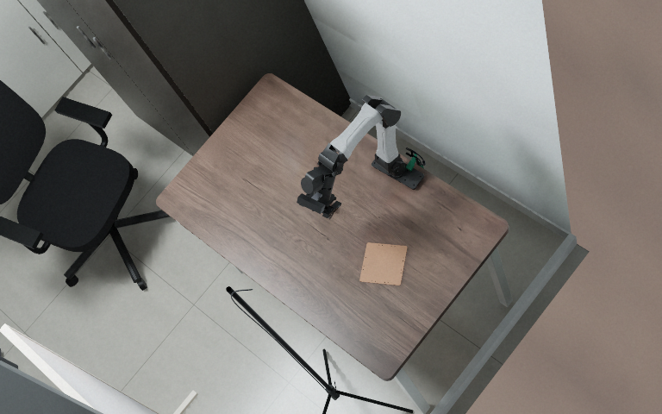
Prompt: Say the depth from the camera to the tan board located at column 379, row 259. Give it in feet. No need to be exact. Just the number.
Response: 12

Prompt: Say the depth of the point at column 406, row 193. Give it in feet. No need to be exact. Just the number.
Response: 12

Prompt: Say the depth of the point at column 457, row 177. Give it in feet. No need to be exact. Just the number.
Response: 15

